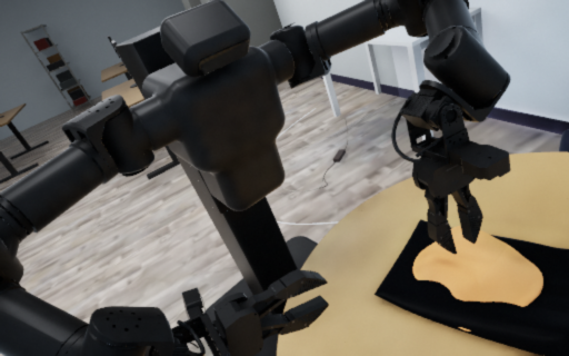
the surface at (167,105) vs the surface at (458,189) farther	surface at (167,105)
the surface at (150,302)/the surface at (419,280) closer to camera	surface at (419,280)
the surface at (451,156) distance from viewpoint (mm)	562
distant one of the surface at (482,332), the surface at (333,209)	surface at (333,209)
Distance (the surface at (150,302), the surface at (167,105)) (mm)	1746
